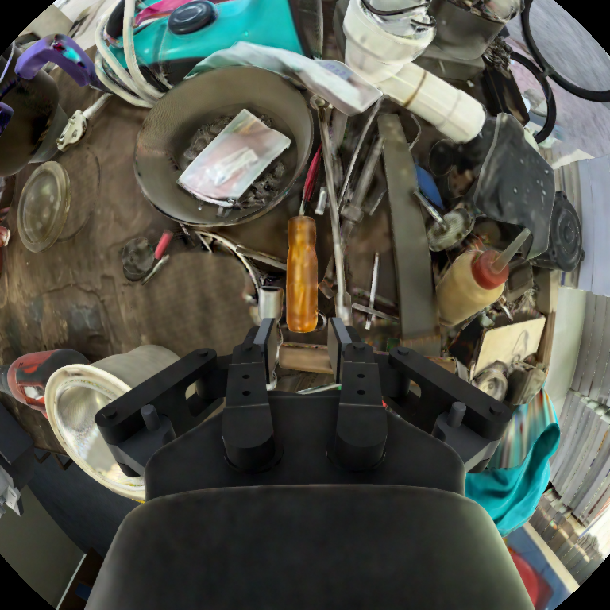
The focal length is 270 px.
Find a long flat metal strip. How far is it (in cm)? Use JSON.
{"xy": [425, 338], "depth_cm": 21.1}
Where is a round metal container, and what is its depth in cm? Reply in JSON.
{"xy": [159, 187], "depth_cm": 19.1}
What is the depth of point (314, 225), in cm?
20.7
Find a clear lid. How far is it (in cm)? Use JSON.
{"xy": [44, 218], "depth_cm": 18.8}
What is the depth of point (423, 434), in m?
0.064
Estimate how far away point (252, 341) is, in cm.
13.1
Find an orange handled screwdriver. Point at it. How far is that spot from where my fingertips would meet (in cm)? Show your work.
Where the fingertips would meet: pixel (302, 337), depth ~ 15.3 cm
Orange handled screwdriver: pixel (303, 314), depth ~ 21.0 cm
Ahead = object depth - fingertip depth = 21.0 - 15.3 = 5.7 cm
Right of the fingertips ~ 0.0 cm
Down from the fingertips ~ -1.1 cm
Total distance = sqrt(ahead**2 + right**2 + down**2) = sqrt(5.7**2 + 0.0**2 + (-1.1)**2) = 5.8 cm
